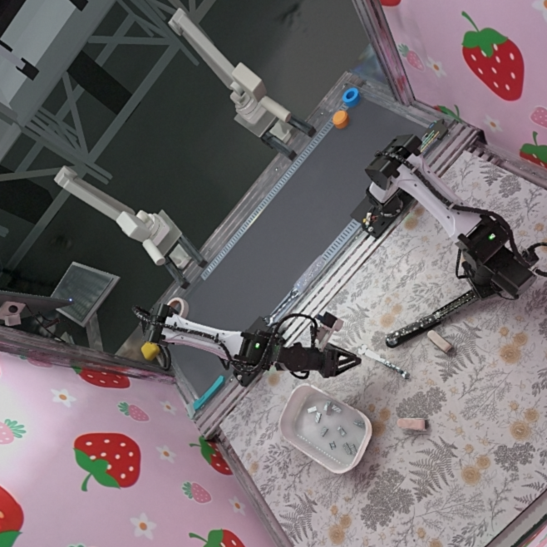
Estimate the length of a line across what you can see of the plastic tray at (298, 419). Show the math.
Real size ≈ 17.0 cm
Edges: (309, 456), (340, 400)
Size in the image = √((340 - 309)² + (456 - 400)²) = 64 px
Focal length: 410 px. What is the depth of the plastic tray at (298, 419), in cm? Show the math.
Depth = focal length × real size / size in the image = 410 × 17.0 / 64 = 108.9 cm
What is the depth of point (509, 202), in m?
1.063
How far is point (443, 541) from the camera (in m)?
0.915
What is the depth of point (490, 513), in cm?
88.8
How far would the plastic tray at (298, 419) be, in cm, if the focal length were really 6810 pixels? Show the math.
Depth = focal length × real size / size in the image = 6810 × 17.0 / 64 = 1808.9 cm
